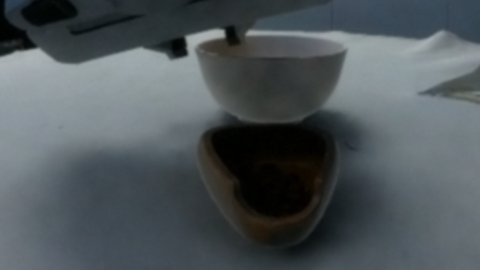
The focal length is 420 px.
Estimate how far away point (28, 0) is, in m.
0.199
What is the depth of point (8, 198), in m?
0.217
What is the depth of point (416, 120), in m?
0.302
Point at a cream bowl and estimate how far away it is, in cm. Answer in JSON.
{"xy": [244, 77], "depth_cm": 27.4}
